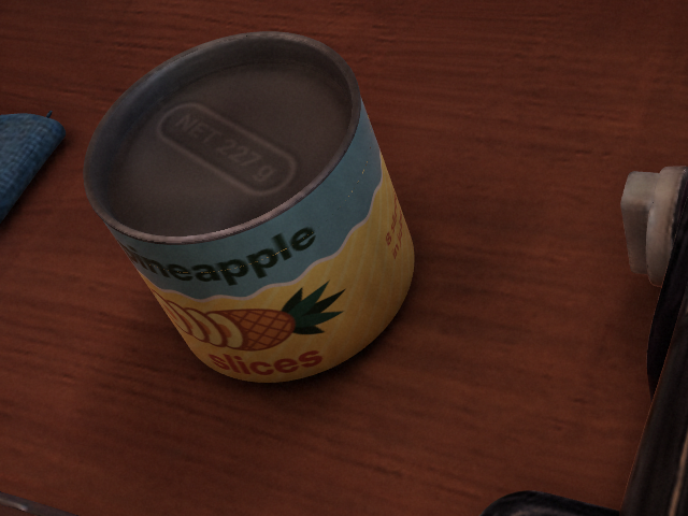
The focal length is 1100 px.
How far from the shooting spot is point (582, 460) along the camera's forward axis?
23.5 cm

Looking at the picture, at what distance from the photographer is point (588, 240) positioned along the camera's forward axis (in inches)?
10.69

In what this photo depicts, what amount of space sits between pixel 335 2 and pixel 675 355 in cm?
20.2

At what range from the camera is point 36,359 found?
297mm

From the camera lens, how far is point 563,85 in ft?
1.009

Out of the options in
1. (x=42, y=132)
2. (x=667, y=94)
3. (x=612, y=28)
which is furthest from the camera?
(x=42, y=132)

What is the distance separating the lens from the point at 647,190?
0.231 meters

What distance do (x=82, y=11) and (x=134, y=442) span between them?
0.190 meters

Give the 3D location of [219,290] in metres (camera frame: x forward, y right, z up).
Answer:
(0.241, -0.027, -0.007)

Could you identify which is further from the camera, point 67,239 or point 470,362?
point 67,239

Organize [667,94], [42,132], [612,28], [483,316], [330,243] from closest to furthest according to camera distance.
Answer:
[330,243] → [483,316] → [667,94] → [612,28] → [42,132]

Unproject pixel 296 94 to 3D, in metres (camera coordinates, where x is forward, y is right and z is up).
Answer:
(0.259, -0.011, 0.039)

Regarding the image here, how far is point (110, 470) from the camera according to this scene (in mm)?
268

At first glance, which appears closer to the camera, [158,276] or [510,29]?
[158,276]

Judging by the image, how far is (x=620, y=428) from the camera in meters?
0.238

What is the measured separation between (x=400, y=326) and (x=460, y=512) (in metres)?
0.053

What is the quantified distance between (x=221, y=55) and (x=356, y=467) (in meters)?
0.104

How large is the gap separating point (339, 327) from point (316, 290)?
1.5 cm

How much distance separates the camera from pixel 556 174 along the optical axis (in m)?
0.288

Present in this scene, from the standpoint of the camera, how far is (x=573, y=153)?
29.1cm

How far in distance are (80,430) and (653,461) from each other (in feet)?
0.496

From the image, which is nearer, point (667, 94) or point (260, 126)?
point (260, 126)

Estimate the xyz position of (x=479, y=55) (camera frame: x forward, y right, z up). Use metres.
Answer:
(0.325, 0.040, 0.060)
